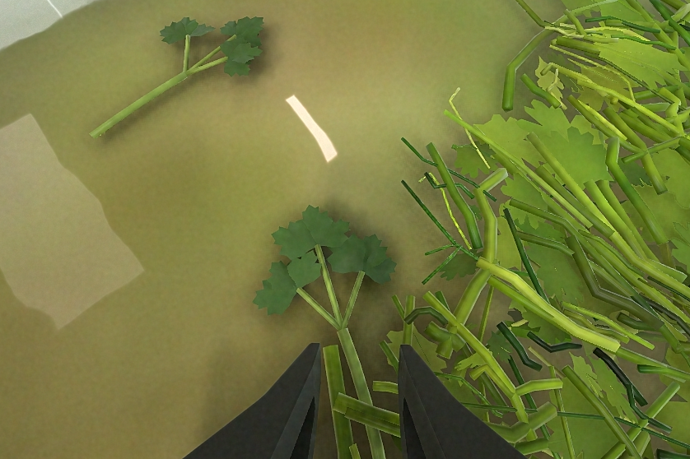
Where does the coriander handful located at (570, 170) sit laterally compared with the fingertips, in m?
right: 0.087 meters
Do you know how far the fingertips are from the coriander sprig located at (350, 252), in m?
0.038 meters
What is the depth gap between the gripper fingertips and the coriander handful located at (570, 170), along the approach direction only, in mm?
62 millimeters
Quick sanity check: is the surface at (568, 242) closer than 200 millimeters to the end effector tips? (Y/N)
Y
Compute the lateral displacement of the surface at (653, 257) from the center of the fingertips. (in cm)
right: 11.0 centimeters
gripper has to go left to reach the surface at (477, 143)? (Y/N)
N
